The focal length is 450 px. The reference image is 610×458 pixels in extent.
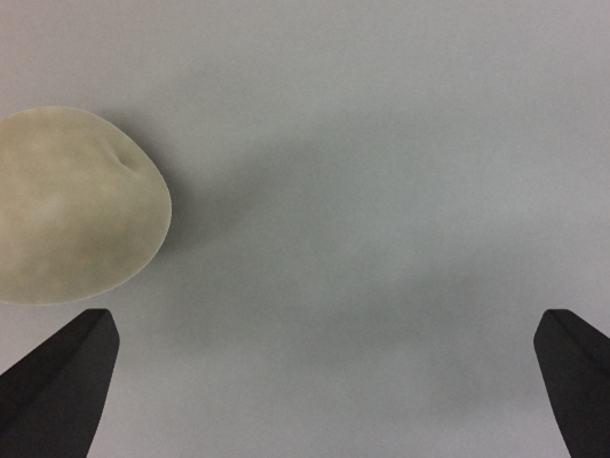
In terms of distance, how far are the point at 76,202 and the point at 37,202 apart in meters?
0.011

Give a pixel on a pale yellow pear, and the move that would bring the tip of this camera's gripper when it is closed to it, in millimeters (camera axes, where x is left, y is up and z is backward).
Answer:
(34, 170), offset (91, 39, -54)

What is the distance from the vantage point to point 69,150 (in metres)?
0.151

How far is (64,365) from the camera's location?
0.241ft

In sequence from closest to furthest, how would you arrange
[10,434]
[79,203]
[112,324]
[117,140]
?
1. [10,434]
2. [112,324]
3. [79,203]
4. [117,140]

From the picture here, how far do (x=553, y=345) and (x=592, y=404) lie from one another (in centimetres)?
1.3

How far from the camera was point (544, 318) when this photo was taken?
0.288ft

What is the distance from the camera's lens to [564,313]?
0.277ft

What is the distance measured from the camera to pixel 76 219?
14.9 cm

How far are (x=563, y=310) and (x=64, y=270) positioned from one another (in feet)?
0.491

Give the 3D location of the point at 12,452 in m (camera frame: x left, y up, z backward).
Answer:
(0.041, -0.031, -0.063)

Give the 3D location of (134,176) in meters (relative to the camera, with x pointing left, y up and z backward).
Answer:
(0.064, 0.020, -0.170)

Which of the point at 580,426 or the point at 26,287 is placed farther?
the point at 26,287

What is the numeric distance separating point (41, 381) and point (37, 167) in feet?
0.324

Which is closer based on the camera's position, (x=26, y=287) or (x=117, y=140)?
(x=26, y=287)

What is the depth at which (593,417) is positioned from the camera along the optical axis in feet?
0.241

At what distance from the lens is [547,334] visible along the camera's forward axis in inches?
3.41

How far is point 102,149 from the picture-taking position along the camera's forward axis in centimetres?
16.1
